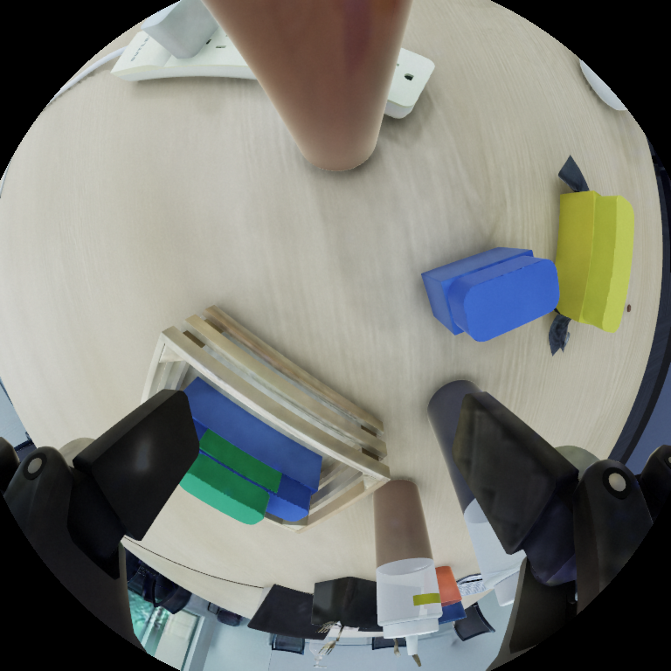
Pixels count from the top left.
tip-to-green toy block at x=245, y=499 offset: Left: 0.052 m; down: 0.091 m; forward: 0.041 m.
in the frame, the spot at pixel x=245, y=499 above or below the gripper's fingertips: Below.
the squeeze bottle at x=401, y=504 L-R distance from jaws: Right: 0.063 m.
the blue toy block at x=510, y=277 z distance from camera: 0.095 m.
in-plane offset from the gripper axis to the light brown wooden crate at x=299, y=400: Left: 0.018 m; down: 0.033 m.
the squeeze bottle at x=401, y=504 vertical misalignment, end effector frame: Down: 0.150 m.
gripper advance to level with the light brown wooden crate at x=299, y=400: 0.072 m.
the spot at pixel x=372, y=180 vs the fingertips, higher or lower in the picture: Higher.
